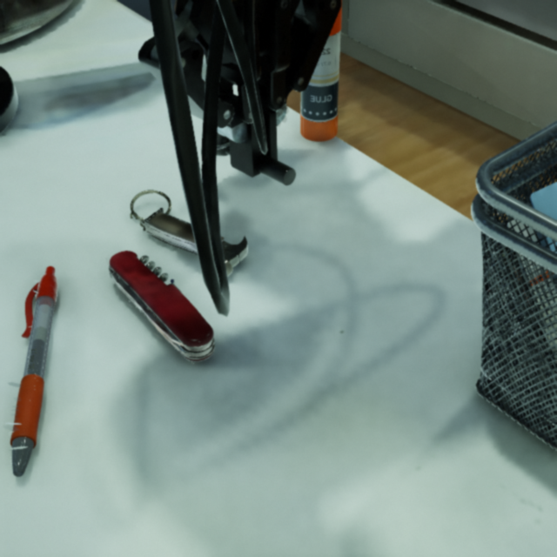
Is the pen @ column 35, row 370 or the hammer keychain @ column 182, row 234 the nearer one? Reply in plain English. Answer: Going with the pen.
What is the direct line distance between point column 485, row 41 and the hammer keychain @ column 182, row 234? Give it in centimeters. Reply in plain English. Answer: Looks like 168.2cm.
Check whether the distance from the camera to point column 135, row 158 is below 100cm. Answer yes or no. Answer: Yes.
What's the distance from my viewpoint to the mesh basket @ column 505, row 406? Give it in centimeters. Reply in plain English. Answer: It's about 38.9cm away.
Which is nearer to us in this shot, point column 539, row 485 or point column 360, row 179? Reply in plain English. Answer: The nearer one is point column 539, row 485.
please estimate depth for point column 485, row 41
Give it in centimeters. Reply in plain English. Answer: About 197.0cm.
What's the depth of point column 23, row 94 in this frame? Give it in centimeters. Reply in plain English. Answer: It's roughly 64.6cm from the lens.
